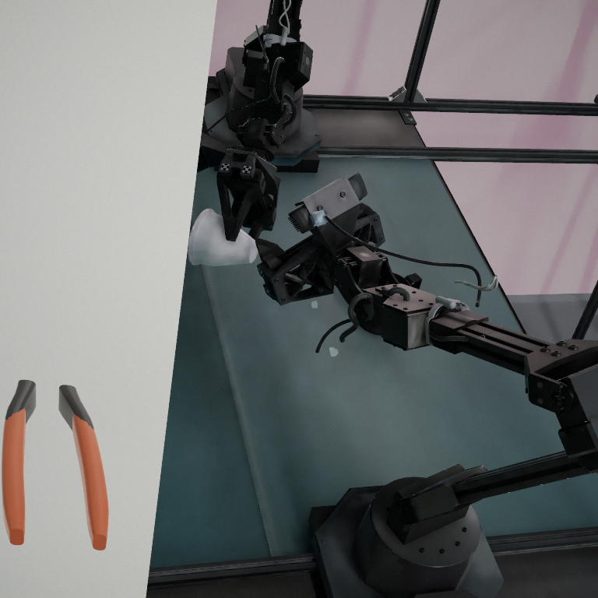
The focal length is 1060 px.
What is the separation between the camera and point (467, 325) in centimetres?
101.8

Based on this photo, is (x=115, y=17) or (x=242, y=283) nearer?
(x=115, y=17)

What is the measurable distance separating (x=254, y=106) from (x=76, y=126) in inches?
39.69

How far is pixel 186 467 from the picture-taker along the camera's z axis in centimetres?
132.4

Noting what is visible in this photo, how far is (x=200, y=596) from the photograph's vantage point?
119.1cm

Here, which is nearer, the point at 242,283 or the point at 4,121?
the point at 4,121

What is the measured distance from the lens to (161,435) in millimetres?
672

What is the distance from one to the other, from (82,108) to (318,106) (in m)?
1.566

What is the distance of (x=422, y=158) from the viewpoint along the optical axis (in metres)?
1.962

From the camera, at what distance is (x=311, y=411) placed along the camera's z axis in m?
1.432

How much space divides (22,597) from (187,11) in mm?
463

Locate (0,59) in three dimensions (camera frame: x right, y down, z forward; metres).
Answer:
(-0.135, -0.108, 0.478)

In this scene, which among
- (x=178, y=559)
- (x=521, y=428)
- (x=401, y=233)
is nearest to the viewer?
(x=178, y=559)

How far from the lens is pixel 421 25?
1.981 meters

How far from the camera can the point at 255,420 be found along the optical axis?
140.4 centimetres

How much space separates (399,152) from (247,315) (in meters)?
0.548

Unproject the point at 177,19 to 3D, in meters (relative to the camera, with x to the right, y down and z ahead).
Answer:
(-0.055, -0.127, 0.484)
